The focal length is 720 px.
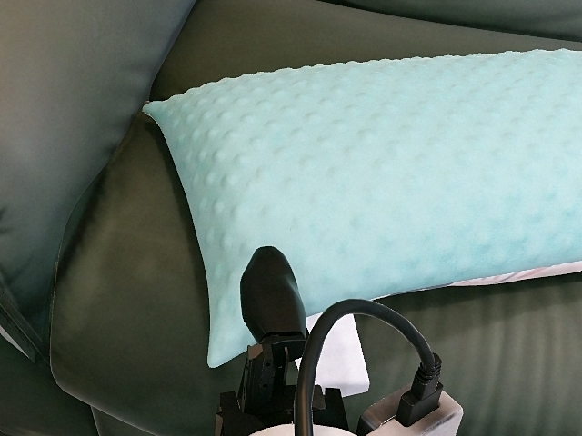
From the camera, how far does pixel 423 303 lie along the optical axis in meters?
0.52

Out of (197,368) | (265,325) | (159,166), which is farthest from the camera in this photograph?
(159,166)

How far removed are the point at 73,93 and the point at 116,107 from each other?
0.187ft

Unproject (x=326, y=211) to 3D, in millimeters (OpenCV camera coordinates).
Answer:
(21, -4, 436)

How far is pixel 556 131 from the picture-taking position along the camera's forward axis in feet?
1.68

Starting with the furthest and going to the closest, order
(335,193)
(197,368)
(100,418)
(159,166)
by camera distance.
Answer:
(100,418), (159,166), (197,368), (335,193)

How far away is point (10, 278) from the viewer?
48.6 centimetres

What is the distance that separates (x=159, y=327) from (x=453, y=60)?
0.31 metres

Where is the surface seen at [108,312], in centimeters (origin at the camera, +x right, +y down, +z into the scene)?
(-13.0, 6.8, 51.1)

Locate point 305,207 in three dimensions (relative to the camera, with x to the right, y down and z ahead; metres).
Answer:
(0.009, -0.006, 0.436)

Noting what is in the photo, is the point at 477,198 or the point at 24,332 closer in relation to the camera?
the point at 477,198

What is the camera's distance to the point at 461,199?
45.9 cm

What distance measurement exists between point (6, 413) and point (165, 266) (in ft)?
1.35

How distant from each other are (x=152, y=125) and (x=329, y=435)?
0.36m

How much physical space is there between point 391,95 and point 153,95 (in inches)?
9.58

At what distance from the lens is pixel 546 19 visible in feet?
2.72

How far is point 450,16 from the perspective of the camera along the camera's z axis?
0.83 meters

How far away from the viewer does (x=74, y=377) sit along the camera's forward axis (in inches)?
21.19

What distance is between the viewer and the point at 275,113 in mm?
490

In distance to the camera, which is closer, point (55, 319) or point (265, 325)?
point (265, 325)

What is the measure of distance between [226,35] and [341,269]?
0.39m

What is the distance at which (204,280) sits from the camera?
0.51m

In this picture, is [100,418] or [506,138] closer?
[506,138]
